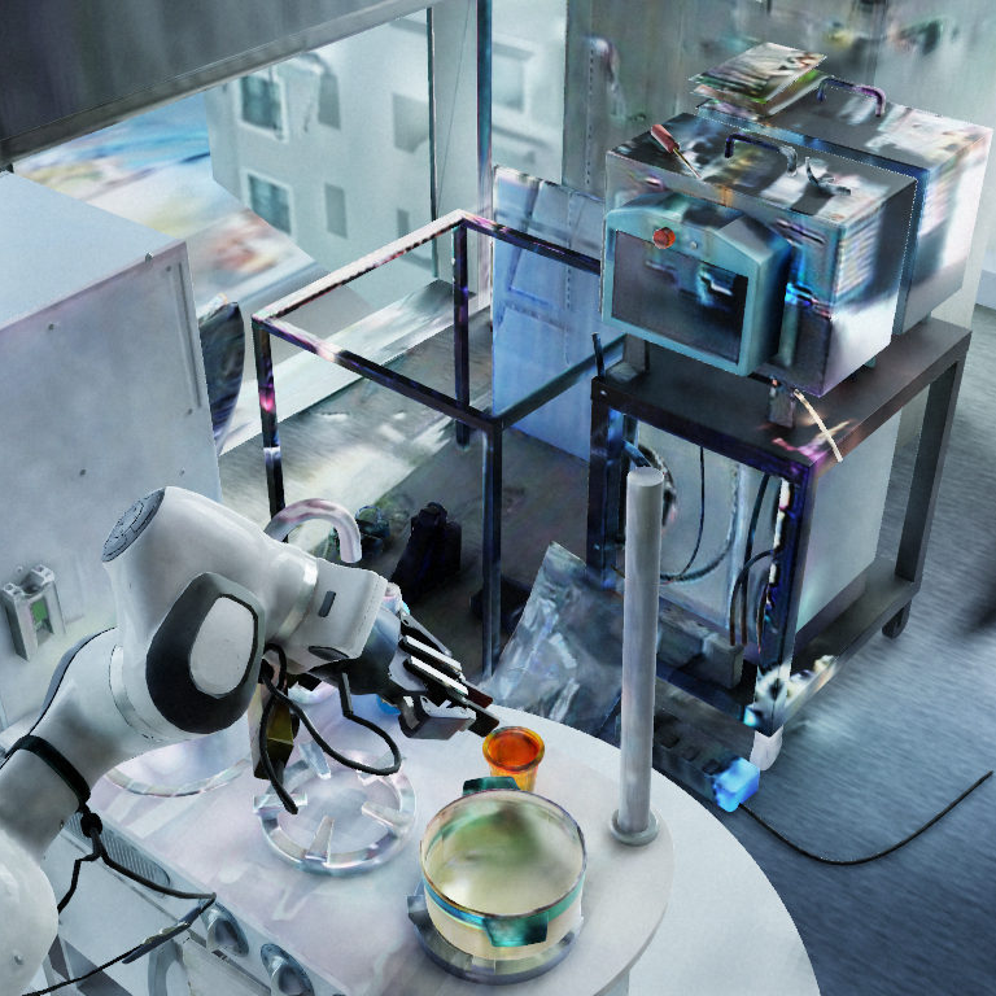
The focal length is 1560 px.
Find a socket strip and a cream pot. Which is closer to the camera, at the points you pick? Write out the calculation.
Socket strip: at (698, 763), depth ≈ 295.4 cm
Cream pot: at (494, 857), depth ≈ 123.9 cm
Depths: 123.9 < 295.4
Closer to the camera: cream pot
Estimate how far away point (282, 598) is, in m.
1.147
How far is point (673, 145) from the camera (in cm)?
260.8
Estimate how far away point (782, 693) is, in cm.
287.1
